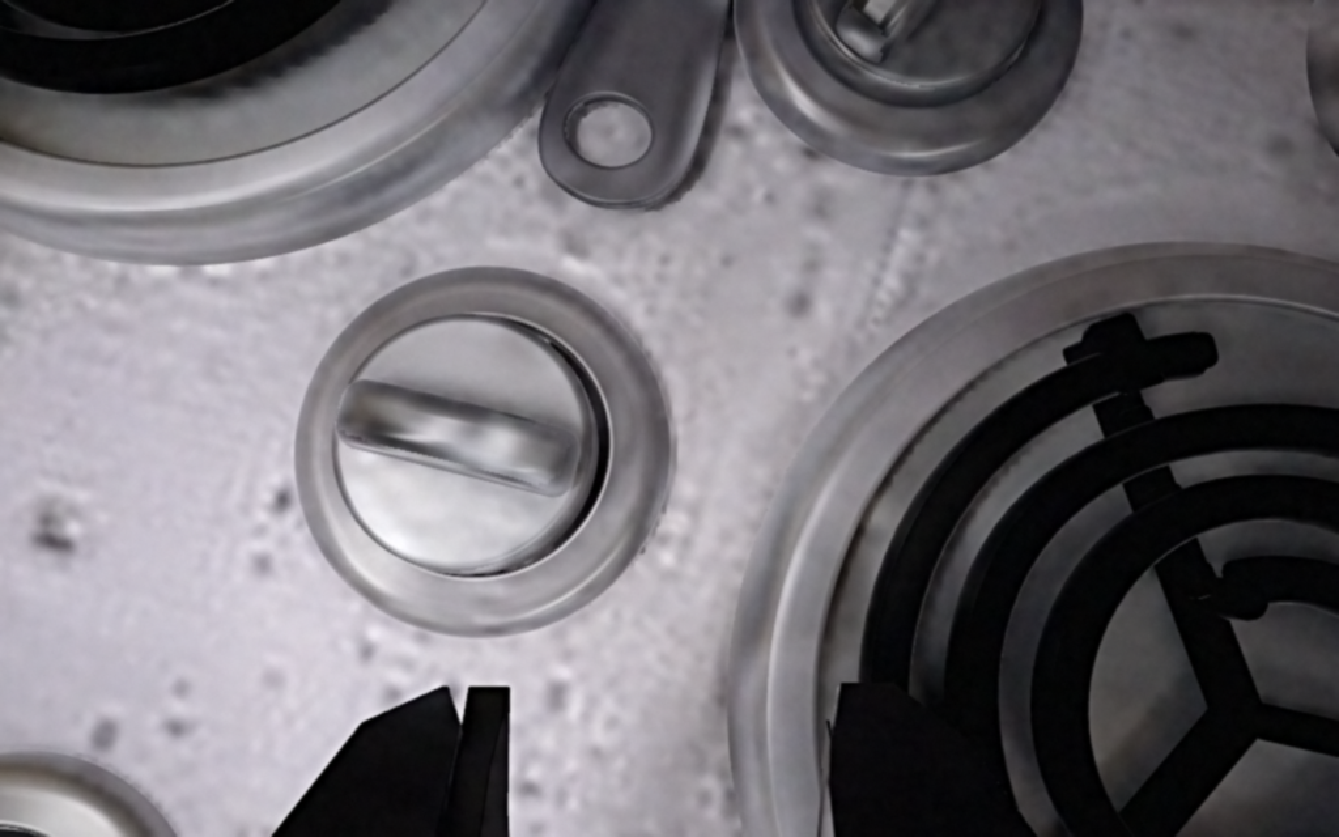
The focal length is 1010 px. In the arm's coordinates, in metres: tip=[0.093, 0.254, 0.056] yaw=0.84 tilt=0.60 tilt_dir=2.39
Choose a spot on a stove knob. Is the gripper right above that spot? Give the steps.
Stove knob: pixel (500, 454)
Where the gripper would land: (660, 695)
Offset right in the image: about -0.019 m
Offset up in the image: about 0.032 m
Image right, in the arm's axes = (cos(yaw), sin(yaw)) = (cos(0.84), sin(0.84)) = (0.667, 0.745)
Image up, in the arm's axes = (-sin(yaw), cos(yaw)) = (-0.745, 0.667)
Move = offset right * image right + offset up * image up = -0.019 * (0.667, 0.745) + 0.032 * (-0.745, 0.667) = (-0.037, 0.007) m
Target = tip + move = (0.093, 0.254) + (-0.037, 0.007) = (0.056, 0.261) m
Distance to move = sqrt((-0.037)^2 + 0.007^2) = 0.038 m
Lined up (within 0.02 m)? 0.038 >= 0.02, so no
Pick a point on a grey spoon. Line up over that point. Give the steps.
Grey spoon: pixel (625, 67)
Where the gripper would land: (660, 695)
Offset right in the image: about -0.005 m
Offset up in the image: about 0.094 m
Image right, in the arm's axes = (cos(yaw), sin(yaw)) = (cos(0.84), sin(0.84)) = (0.667, 0.745)
Image up, in the arm's axes = (-sin(yaw), cos(yaw)) = (-0.745, 0.667)
Move = offset right * image right + offset up * image up = -0.005 * (0.667, 0.745) + 0.094 * (-0.745, 0.667) = (-0.073, 0.059) m
Target = tip + move = (0.093, 0.254) + (-0.073, 0.059) = (0.020, 0.313) m
Distance to move = sqrt((-0.073)^2 + 0.059^2) = 0.094 m
Lined up already (within 0.02 m)? 0.094 >= 0.02, so no
